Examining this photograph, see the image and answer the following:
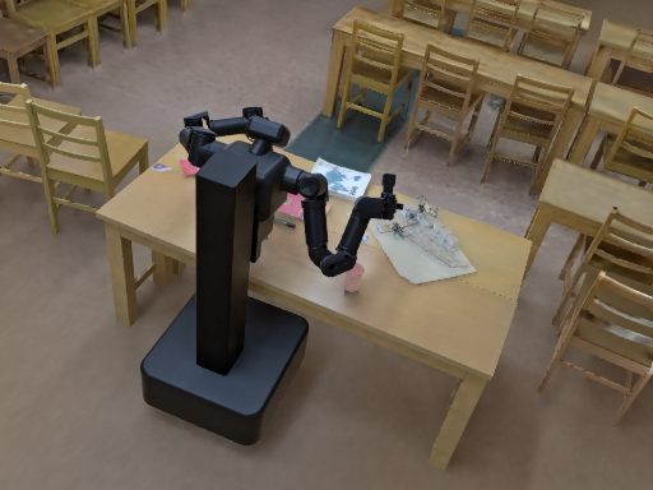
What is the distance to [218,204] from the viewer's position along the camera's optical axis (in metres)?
2.241

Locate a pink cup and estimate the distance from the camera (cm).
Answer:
(357,273), 272.8 cm

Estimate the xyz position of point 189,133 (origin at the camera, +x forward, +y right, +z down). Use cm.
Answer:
(259.8, -53.5, -43.6)

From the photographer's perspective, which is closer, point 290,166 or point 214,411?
point 290,166

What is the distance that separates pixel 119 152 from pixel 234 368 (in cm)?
150.4

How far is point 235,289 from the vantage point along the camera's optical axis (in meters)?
2.544

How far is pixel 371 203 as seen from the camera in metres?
2.417

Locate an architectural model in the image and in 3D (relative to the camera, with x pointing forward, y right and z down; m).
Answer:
(432, 255), at (2.950, 0.472, 0.048)

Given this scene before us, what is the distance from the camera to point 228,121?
286.9 centimetres

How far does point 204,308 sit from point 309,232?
1.733 ft

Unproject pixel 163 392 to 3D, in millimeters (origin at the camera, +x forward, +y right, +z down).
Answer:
(2832, -692, 627)

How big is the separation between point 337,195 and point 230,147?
0.815m

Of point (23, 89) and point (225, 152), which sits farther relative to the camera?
point (23, 89)

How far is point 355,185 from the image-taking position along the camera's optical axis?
3215 mm

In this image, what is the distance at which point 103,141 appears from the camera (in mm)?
3283

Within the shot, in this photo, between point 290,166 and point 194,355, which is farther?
point 194,355

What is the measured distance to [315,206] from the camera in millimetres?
2436

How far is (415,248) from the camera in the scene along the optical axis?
2.972 m

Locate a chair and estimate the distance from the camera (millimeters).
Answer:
(86, 152), 3628 millimeters

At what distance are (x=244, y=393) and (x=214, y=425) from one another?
0.203 metres
